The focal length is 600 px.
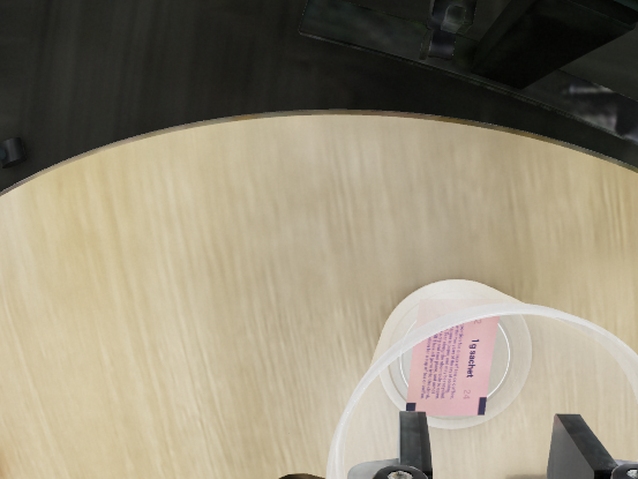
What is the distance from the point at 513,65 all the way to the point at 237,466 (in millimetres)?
620

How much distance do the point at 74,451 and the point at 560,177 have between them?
261 millimetres

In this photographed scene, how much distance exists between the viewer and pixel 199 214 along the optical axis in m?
0.25

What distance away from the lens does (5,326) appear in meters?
0.27

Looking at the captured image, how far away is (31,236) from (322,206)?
0.449 ft

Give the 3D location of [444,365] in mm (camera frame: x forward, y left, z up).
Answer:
(238, -52, -52)

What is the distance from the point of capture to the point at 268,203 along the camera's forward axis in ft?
0.81

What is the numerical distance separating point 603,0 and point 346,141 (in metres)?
0.30

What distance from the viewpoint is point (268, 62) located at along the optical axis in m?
0.96

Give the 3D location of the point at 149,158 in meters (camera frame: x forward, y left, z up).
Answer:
(0.249, 0.073, 0.035)

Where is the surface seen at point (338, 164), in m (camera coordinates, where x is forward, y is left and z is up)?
(0.241, -0.008, 0.030)

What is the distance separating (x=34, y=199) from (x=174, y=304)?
0.276 feet

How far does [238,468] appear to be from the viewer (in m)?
0.26

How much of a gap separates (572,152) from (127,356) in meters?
0.21

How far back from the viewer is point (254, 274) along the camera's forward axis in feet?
0.82

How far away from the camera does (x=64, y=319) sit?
0.26 m

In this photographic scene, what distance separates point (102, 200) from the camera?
0.25m

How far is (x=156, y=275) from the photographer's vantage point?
254mm
